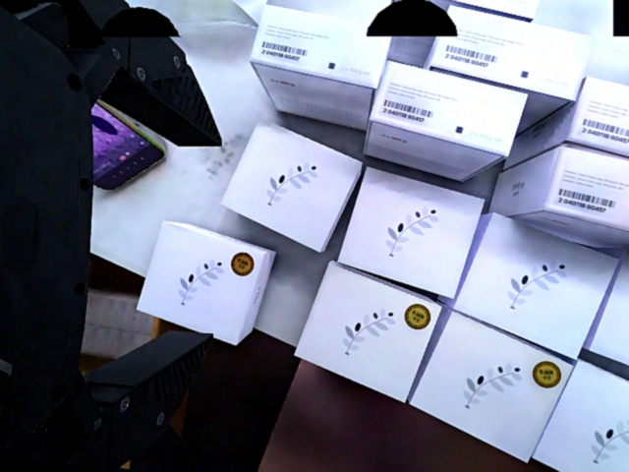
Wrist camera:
Relative to the camera, the point at (447,173) sits at a depth of 29 centimeters.
From the lens, the point at (325,189) is about 27 centimeters away.
From the camera's viewpoint, the farther of the point at (430,392) and the point at (466,90) is the point at (430,392).
